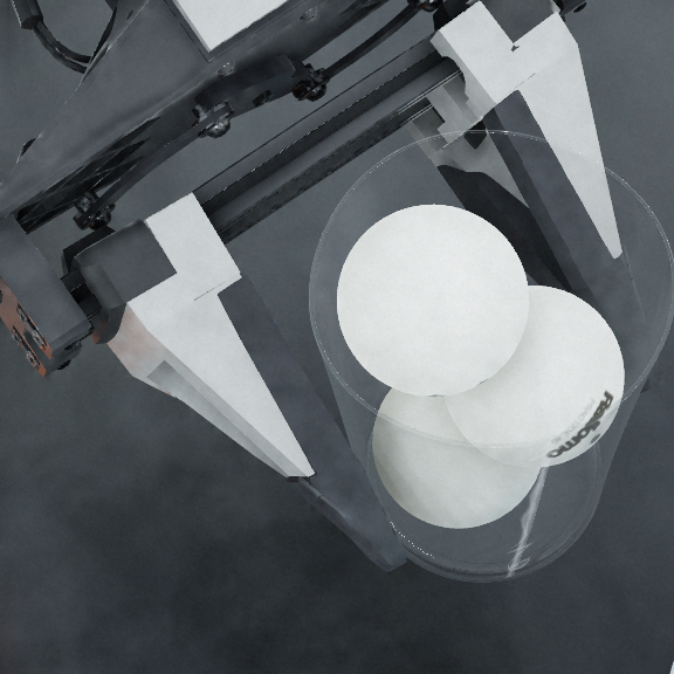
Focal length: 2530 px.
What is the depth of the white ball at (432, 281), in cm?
51.7
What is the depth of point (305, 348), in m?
0.725
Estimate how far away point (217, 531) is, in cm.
70.1
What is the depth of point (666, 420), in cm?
71.5
